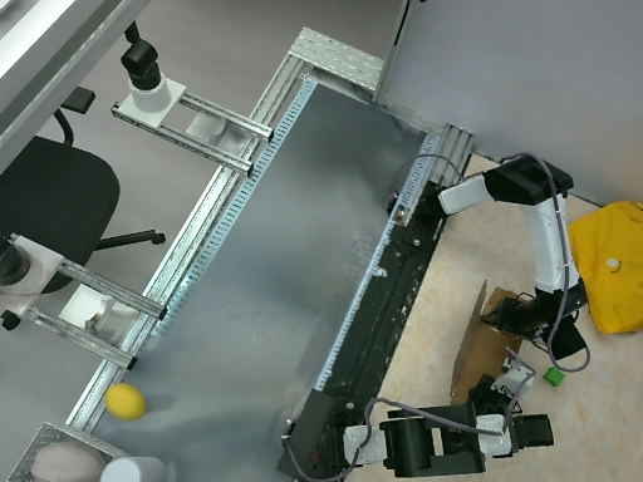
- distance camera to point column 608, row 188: 140.7 centimeters
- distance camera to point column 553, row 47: 111.8 centimeters
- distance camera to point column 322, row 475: 103.0 centimeters
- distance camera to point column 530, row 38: 112.3 centimeters
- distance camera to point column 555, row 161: 140.6 centimeters
